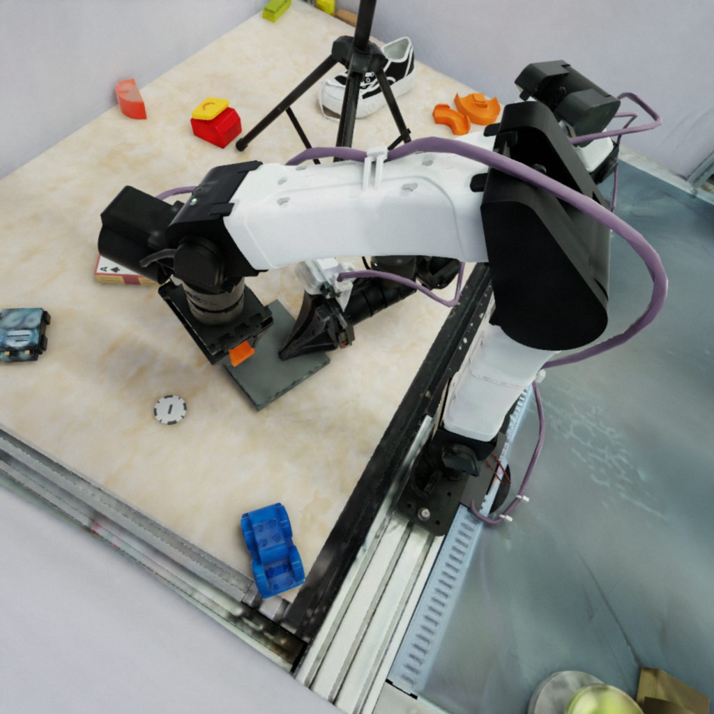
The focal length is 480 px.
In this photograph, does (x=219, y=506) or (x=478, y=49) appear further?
(x=478, y=49)

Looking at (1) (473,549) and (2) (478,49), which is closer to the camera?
(1) (473,549)

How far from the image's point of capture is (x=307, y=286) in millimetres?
543

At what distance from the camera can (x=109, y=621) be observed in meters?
0.259

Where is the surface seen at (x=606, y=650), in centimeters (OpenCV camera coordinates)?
(30.3, 35.6, 57.6)

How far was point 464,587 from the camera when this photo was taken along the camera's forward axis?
58.0cm

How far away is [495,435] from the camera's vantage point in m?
0.484

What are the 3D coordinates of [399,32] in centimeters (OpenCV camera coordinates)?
(10.5, -79.2, 115.9)

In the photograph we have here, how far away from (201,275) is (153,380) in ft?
1.059

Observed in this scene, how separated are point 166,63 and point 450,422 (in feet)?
2.954

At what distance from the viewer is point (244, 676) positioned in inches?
13.29

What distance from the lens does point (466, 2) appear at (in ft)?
3.435

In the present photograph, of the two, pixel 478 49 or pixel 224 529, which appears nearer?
pixel 224 529

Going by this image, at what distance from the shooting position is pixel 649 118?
104.1cm

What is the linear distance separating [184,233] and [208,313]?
12.4 cm

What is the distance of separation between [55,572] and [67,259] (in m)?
0.536

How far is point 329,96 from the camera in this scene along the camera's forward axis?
929mm
